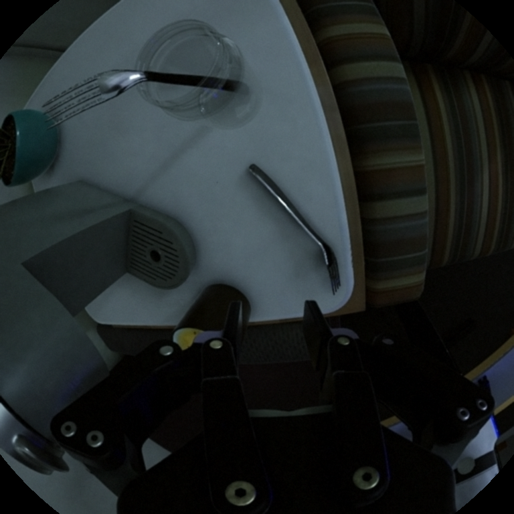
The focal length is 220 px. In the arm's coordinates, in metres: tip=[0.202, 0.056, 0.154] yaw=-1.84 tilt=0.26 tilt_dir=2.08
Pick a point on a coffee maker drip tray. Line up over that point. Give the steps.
Coffee maker drip tray: at (183, 231)
Going straight down, the gripper lands at: (288, 229)
Offset right in the picture ~ -0.133 m
Offset up in the picture ~ -0.004 m
Picture right, in the arm's axes = (cos(yaw), sin(yaw)) = (cos(-1.84), sin(-1.84)) = (-0.266, -0.964)
Picture up, in the arm's axes = (-sin(yaw), cos(yaw)) = (0.964, -0.266)
Move = offset right * picture right + offset up * picture up = -0.133 * (-0.266, -0.964) + (-0.004) * (0.964, -0.266) = (0.032, 0.129) m
Goal = tip + move = (0.202, 0.056) + (0.032, 0.129) = (0.234, 0.185) m
Length of the move = sqrt(0.032**2 + 0.129**2) = 0.133 m
Already lined up (within 0.02 m)? 0.133 >= 0.02, so no
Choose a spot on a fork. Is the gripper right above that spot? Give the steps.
Fork: at (278, 195)
Going straight down, the gripper lands at: (288, 229)
Offset right in the picture ~ -0.013 m
Offset up in the picture ~ 0.043 m
Picture right, in the arm's axes = (cos(yaw), sin(yaw)) = (cos(-1.84), sin(-1.84)) = (-0.266, -0.964)
Picture up, in the arm's axes = (-sin(yaw), cos(yaw)) = (0.964, -0.266)
Move = offset right * picture right + offset up * picture up = -0.013 * (-0.266, -0.964) + 0.043 * (0.964, -0.266) = (0.045, 0.001) m
Goal = tip + move = (0.202, 0.056) + (0.045, 0.001) = (0.247, 0.057) m
Length of the move = sqrt(0.045**2 + 0.001**2) = 0.045 m
Lined up (within 0.02 m)? 0.045 >= 0.02, so no
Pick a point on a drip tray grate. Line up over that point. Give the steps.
Drip tray grate: at (156, 255)
Going straight down, the gripper lands at: (288, 229)
Offset right in the picture ~ -0.182 m
Offset up in the picture ~ -0.042 m
Picture right, in the arm's axes = (cos(yaw), sin(yaw)) = (cos(-1.84), sin(-1.84)) = (-0.266, -0.964)
Picture up, in the arm's axes = (-sin(yaw), cos(yaw)) = (0.964, -0.266)
Move = offset right * picture right + offset up * picture up = -0.182 * (-0.266, -0.964) + (-0.042) * (0.964, -0.266) = (0.008, 0.187) m
Goal = tip + move = (0.202, 0.056) + (0.008, 0.187) = (0.210, 0.243) m
Length of the move = sqrt(0.008**2 + 0.187**2) = 0.187 m
Already lined up (within 0.02 m)? 0.187 >= 0.02, so no
